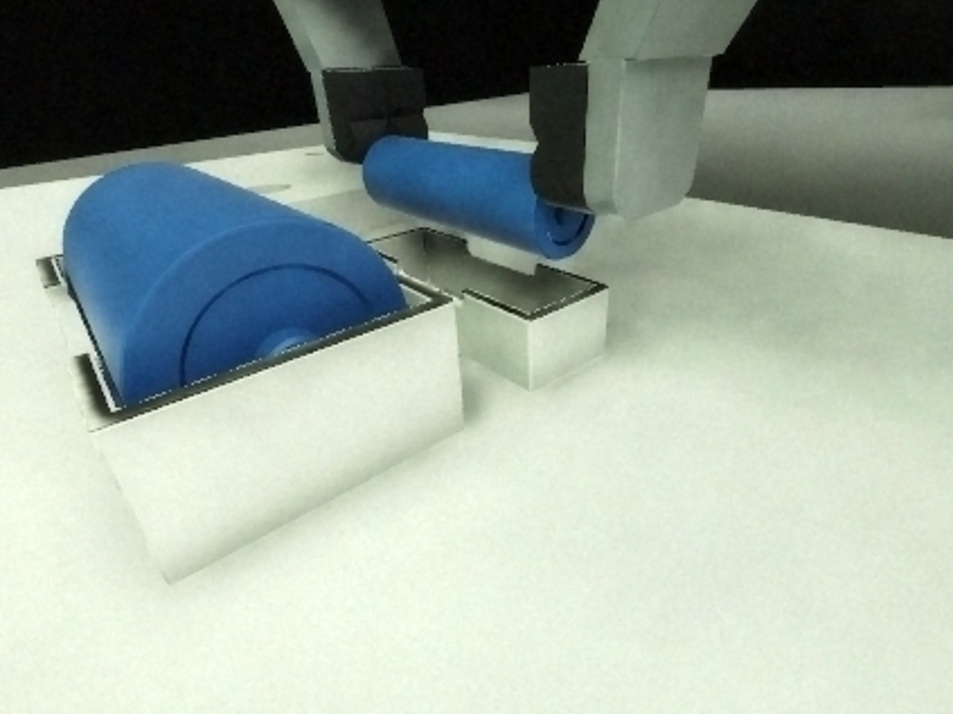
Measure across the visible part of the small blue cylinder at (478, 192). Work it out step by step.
True size: about 1.4 cm
Edge pixels: (465, 234), (492, 149)
Size in the image = sqrt((492 - 465)^2 + (234 - 149)^2) = 89 px
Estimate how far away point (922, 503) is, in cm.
6.0
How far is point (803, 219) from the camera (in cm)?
15.9
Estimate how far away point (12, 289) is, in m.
0.14
